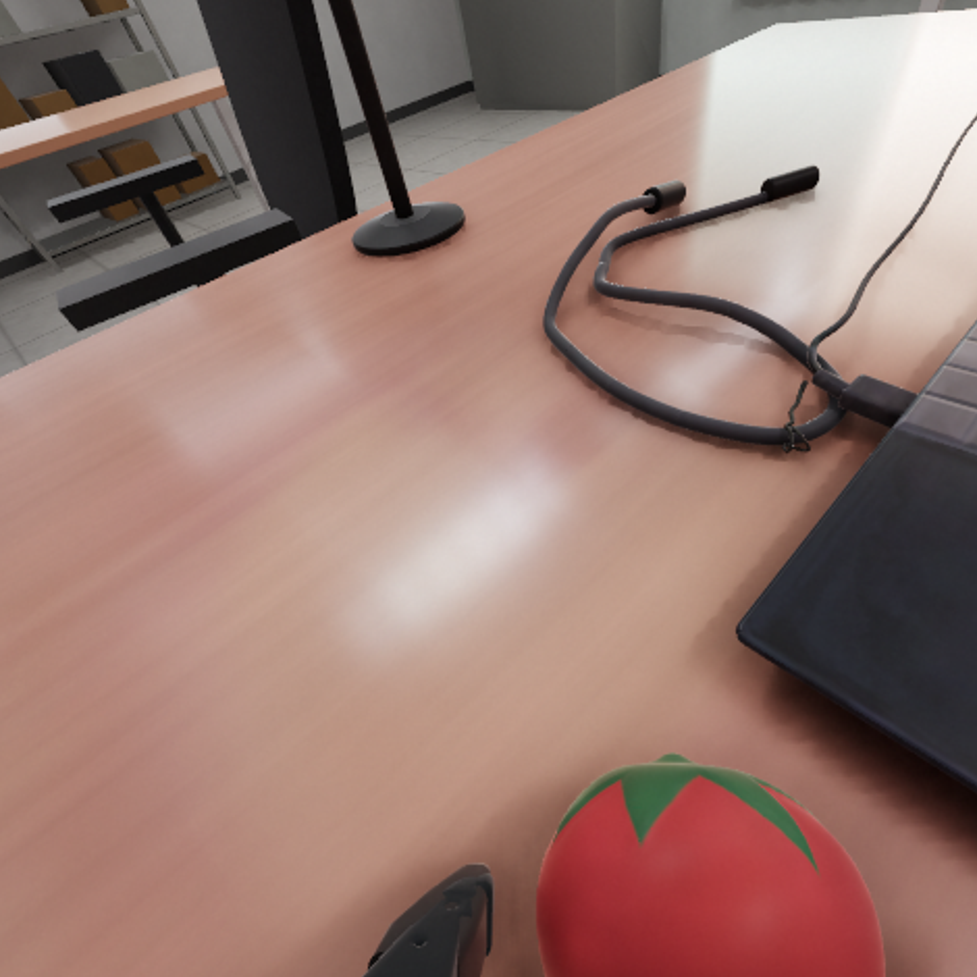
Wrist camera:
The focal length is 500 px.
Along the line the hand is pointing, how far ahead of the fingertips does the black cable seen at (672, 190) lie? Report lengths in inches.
7.6 inches
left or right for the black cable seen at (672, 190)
right
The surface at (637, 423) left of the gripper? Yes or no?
no
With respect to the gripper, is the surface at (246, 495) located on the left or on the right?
left
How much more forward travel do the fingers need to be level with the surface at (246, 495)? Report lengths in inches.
4.2 inches
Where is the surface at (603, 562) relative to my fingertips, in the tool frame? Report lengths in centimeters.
1.9 centimeters to the right, 6.6 centimeters up, 5.9 centimeters forward
